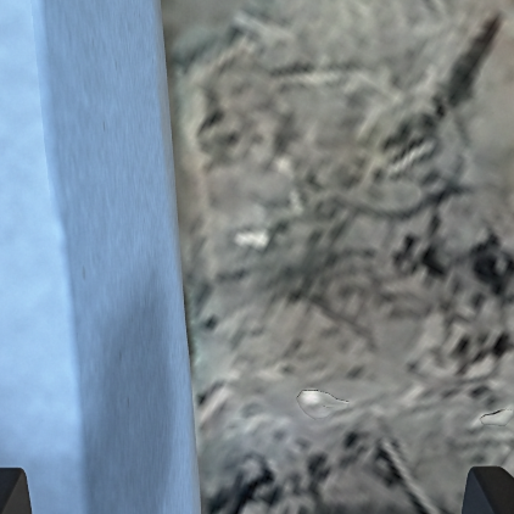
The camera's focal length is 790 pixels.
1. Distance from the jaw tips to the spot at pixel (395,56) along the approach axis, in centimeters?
25.9 centimeters or so.
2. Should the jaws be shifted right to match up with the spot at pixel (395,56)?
Yes.
